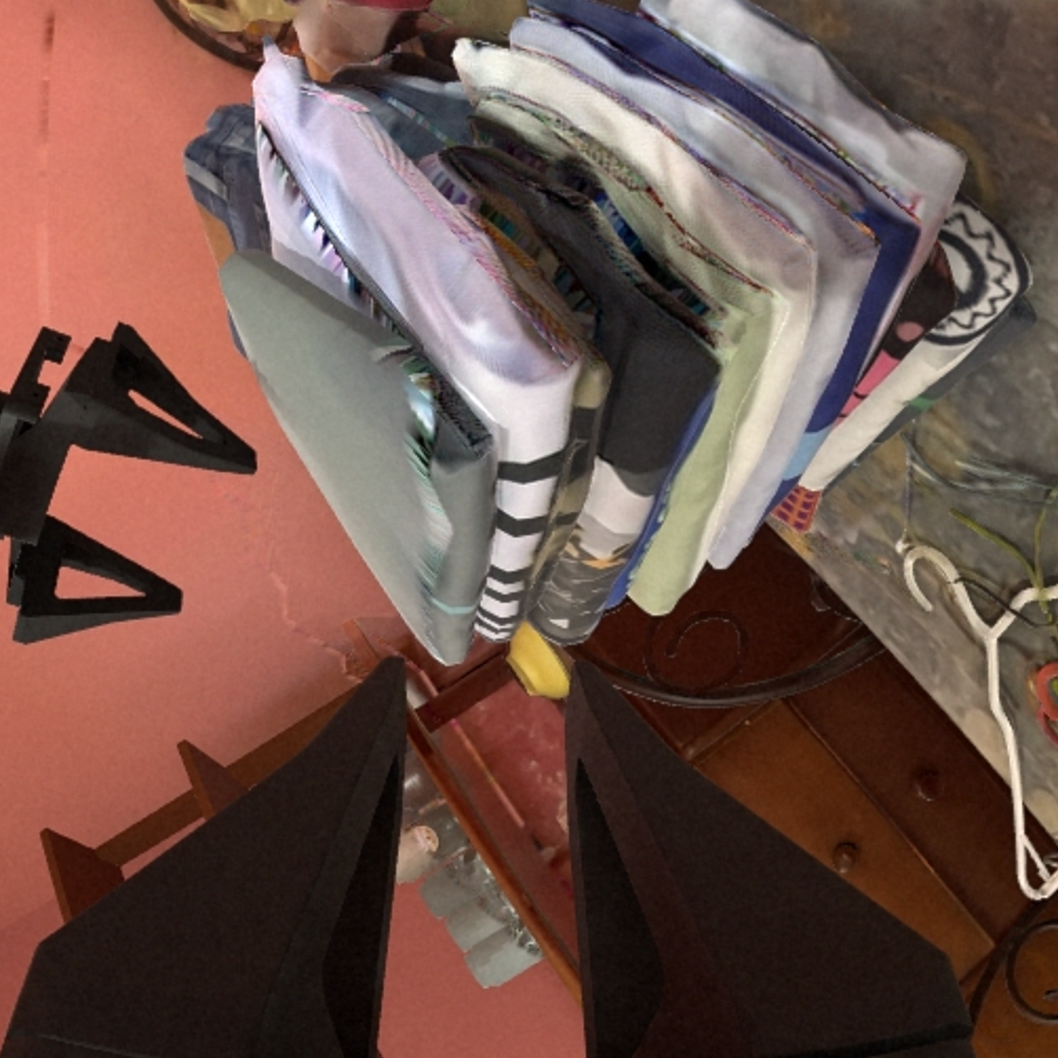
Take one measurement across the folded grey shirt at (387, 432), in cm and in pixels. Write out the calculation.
Real size: about 13.2 cm
Edge pixels: (284, 265), (484, 588)
Apparent size = sqrt((484 - 284)^2 + (588 - 265)^2) = 380 px
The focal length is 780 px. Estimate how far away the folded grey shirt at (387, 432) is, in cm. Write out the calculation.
Depth = focal length * real size / apparent size = 780 * 13.2 / 380 = 27.1 cm
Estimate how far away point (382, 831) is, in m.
0.104
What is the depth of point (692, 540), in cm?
36.9
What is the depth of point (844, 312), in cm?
22.3
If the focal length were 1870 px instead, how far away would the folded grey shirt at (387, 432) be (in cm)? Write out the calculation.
Depth = focal length * real size / apparent size = 1870 * 13.2 / 380 = 65.0 cm
